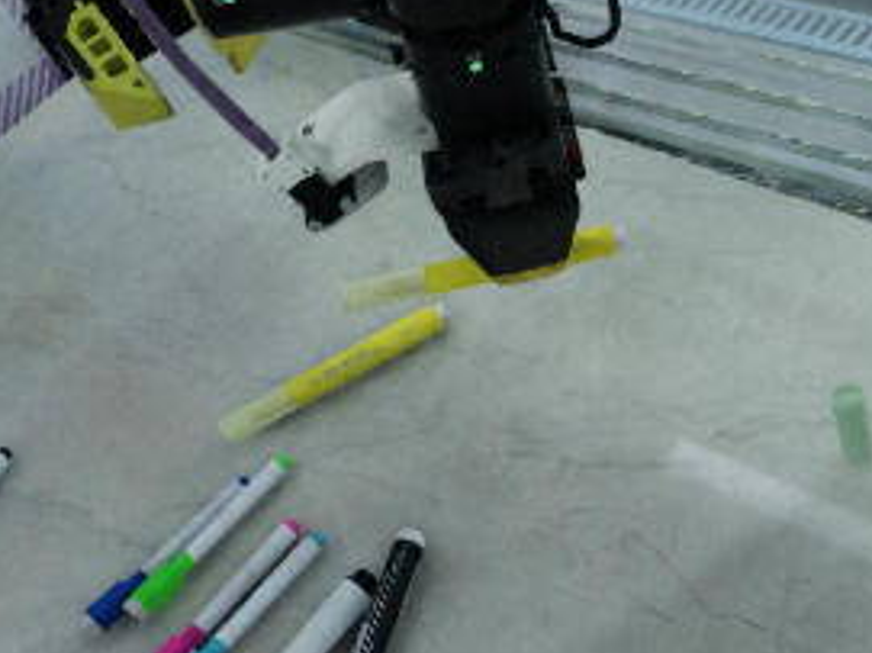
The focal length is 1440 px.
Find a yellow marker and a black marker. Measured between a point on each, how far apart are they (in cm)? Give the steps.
Yellow marker: at (342, 371), depth: about 78.7 cm
Black marker: at (368, 651), depth: about 65.8 cm
Offset in the image plane: about 14.3 cm
Depth offset = 78.7 - 65.8 = 12.9 cm
Distance = sqrt(offset in the image plane^2 + depth offset^2) = sqrt(14.3^2 + 12.9^2) = 19.3 cm
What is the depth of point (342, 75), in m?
0.995
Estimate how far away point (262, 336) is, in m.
0.845
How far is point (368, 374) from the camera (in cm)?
79.6
